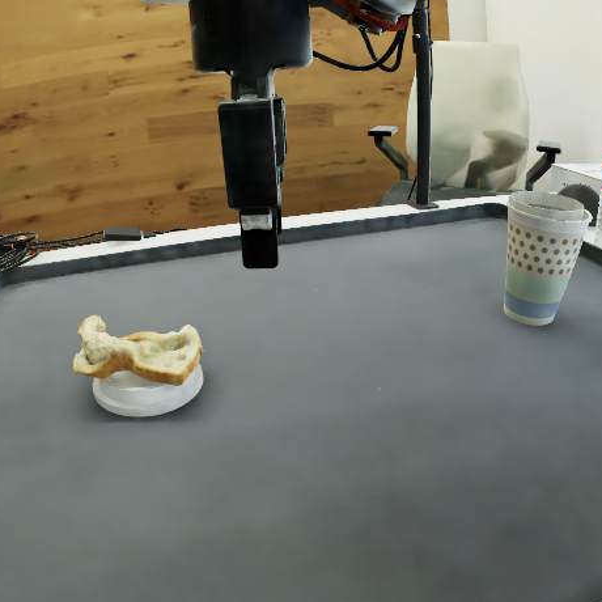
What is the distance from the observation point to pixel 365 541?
0.253m

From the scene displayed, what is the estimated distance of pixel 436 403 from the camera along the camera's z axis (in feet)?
1.198

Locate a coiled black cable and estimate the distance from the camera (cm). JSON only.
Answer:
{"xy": [18, 246], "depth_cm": 71.0}

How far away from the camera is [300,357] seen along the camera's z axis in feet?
1.410

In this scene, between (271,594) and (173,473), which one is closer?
(271,594)

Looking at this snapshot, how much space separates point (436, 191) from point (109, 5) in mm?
1510

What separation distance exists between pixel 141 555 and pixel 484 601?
0.607 ft

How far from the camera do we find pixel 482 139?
1796 mm

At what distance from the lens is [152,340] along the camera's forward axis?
37.4 cm

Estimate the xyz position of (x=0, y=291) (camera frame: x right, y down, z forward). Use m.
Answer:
(-0.402, -0.012, 0.582)

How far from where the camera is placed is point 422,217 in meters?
0.766

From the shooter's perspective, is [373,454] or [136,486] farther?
[373,454]

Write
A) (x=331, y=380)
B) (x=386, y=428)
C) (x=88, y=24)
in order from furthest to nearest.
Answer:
(x=88, y=24) > (x=331, y=380) > (x=386, y=428)

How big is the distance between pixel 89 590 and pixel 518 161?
6.293 feet

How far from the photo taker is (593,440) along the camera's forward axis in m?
0.312

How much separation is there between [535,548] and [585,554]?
1.25 inches

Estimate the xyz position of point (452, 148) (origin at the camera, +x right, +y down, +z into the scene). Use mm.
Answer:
(612, -593, 1852)

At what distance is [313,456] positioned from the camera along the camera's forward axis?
31.8 cm

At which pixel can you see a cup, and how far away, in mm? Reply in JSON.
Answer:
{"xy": [546, 237], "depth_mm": 422}
